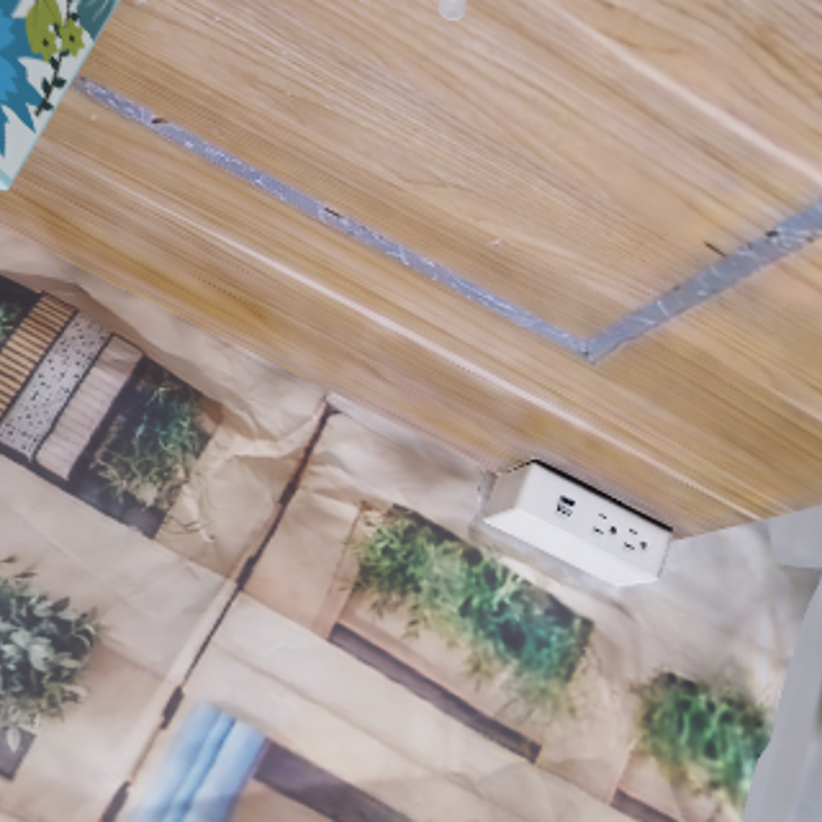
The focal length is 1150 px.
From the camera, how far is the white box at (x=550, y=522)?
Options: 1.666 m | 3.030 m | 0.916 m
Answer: 0.916 m
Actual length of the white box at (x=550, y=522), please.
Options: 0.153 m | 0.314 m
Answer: 0.153 m
